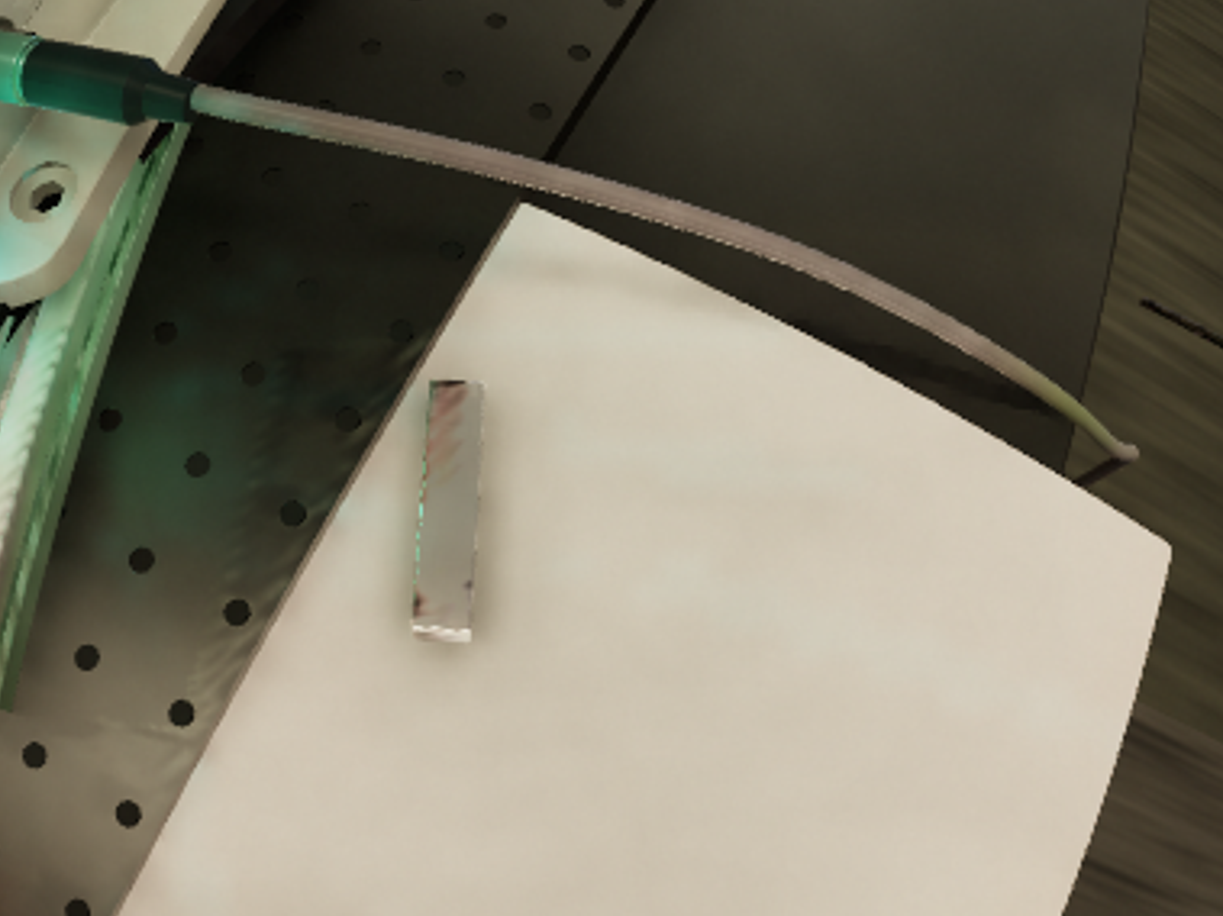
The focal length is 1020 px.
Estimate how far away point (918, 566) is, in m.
0.23
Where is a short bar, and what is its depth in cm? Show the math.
Position in the image: (443, 578)
Edge pixels: (439, 641), (459, 380)
Size in pixels = √((459 - 439)² + (641 - 380)²) = 262 px
True size ≈ 5.9 cm
Depth = focal length × true size / size in pixels = 1020 × 5.9 / 262 = 23.0 cm
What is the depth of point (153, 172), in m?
0.24
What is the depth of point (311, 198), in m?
0.24
